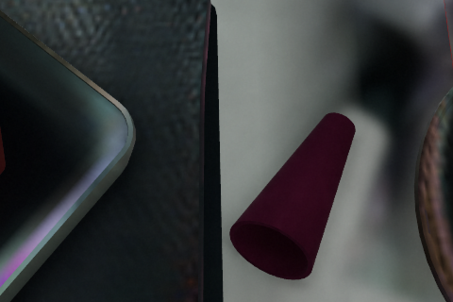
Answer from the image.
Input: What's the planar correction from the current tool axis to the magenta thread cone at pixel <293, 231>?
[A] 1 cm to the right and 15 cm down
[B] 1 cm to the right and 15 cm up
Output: A
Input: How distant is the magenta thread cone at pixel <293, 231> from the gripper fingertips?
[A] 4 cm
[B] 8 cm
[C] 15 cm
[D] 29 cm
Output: D
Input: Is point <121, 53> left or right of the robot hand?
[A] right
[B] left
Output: B
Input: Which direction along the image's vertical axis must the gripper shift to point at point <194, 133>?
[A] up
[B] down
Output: B
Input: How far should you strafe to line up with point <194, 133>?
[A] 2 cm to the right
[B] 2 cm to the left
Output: B
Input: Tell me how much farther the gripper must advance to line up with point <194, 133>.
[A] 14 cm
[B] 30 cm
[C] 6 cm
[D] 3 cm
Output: C
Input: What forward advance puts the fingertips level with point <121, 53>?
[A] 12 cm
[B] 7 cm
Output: B
